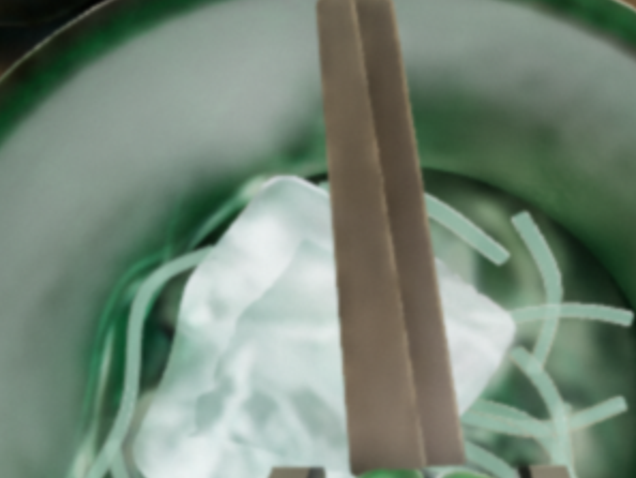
> How far from the camera would you say pixel (x=435, y=329) is?
14.8 centimetres.
> Could you estimate how far the green scissors seen at (x=397, y=393) is from the camera?
14.8 centimetres.
> Of the two, pixel (x=592, y=401) and pixel (x=28, y=264), which one is farther back?
Pixel (x=592, y=401).
> Straight-line distance, pixel (x=592, y=401) to the green scissors seen at (x=397, y=393)?
12.5 centimetres.
> Where along the depth axis is pixel (x=542, y=193), counting from the camera?
25.5 centimetres.
> Compute the depth of pixel (x=598, y=170) in camera coordinates.
22.0 centimetres.
> Distance, pixel (x=28, y=264) to pixel (x=157, y=202)?
3.7 centimetres.
> Depth to pixel (x=157, y=202), please.
23.9 centimetres.
